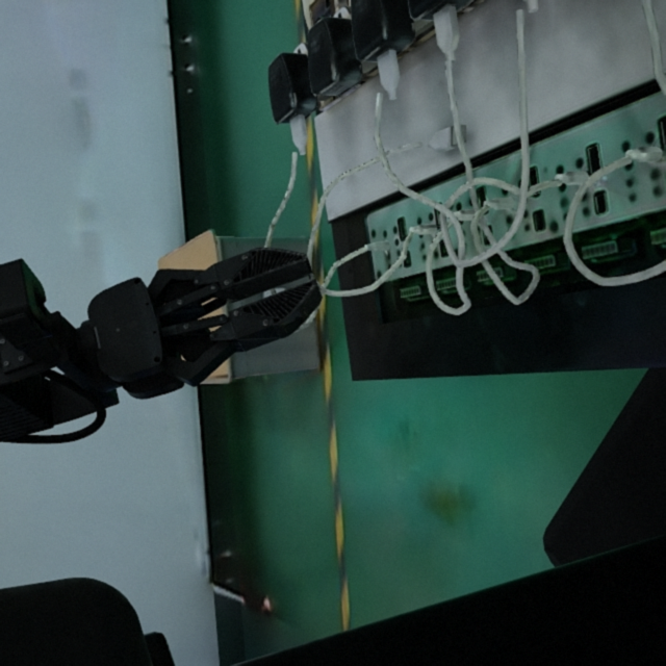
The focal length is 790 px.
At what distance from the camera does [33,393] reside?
0.613 metres

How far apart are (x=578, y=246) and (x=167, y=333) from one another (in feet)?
0.969

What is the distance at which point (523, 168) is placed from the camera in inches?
16.79

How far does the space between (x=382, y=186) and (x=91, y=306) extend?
0.811 ft

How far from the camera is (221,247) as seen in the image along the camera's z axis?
2.207 metres

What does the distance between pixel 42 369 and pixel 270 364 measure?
171.7cm

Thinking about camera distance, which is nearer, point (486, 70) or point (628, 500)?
point (486, 70)

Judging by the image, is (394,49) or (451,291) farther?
(451,291)

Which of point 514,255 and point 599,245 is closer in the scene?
point 599,245

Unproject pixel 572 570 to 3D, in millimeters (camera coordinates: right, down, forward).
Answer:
(234, 232, 775)

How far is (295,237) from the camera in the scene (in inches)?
91.83

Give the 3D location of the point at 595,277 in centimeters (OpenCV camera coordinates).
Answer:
(12.7, -2.7, 38.4)

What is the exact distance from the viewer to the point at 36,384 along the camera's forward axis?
0.624 metres

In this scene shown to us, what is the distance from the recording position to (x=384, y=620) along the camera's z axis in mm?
677

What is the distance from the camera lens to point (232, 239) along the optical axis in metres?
2.228

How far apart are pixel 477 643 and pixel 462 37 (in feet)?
1.598

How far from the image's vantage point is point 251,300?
7.376ft
